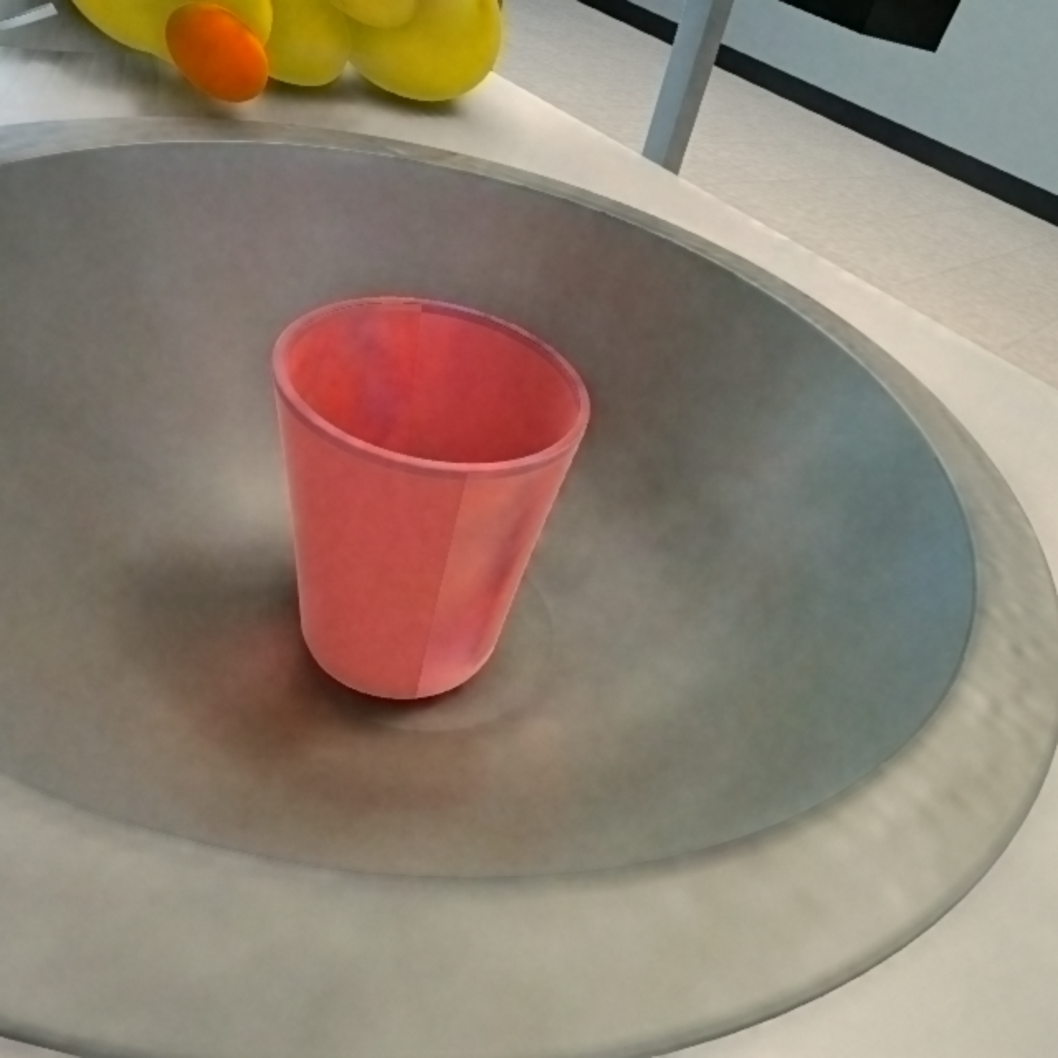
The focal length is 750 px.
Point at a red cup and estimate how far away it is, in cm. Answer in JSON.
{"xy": [414, 467], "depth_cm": 8.7}
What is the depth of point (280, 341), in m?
0.10
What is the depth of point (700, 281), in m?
0.15
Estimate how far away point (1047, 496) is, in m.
0.12
